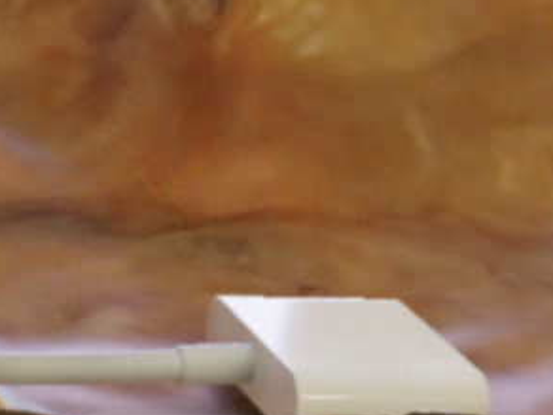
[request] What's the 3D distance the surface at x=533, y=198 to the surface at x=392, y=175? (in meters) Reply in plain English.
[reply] The Euclidean distance from the surface at x=533, y=198 to the surface at x=392, y=175 measures 0.021 m.
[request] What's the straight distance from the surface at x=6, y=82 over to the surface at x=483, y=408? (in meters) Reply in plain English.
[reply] Straight-line distance, the surface at x=6, y=82 to the surface at x=483, y=408: 0.123 m.
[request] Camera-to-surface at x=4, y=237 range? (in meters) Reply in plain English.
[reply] Relative to the camera, the surface at x=4, y=237 sits at a depth of 0.464 m.
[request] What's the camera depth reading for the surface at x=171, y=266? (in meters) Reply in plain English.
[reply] The surface at x=171, y=266 has a depth from the camera of 0.464 m.
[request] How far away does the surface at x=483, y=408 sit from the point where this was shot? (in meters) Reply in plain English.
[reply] Looking through the camera, the surface at x=483, y=408 is about 0.407 m away.
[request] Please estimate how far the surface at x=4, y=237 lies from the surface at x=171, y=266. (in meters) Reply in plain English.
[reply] A string stretched from the surface at x=4, y=237 to the surface at x=171, y=266 would measure 0.024 m.
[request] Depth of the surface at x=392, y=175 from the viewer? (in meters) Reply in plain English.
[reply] Relative to the camera, the surface at x=392, y=175 sits at a depth of 0.482 m.
